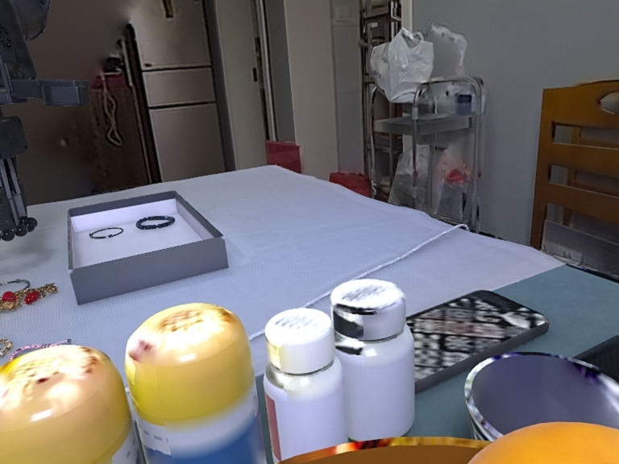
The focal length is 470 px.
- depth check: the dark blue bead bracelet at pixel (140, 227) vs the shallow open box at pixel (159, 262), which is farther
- the dark blue bead bracelet
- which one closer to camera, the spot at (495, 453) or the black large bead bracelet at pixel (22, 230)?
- the spot at (495, 453)
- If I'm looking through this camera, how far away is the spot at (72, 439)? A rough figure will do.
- 19 centimeters
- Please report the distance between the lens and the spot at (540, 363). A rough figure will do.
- 24 centimeters
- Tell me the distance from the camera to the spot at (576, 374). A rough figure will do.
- 23 centimeters
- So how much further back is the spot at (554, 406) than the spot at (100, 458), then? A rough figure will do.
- 4 centimeters
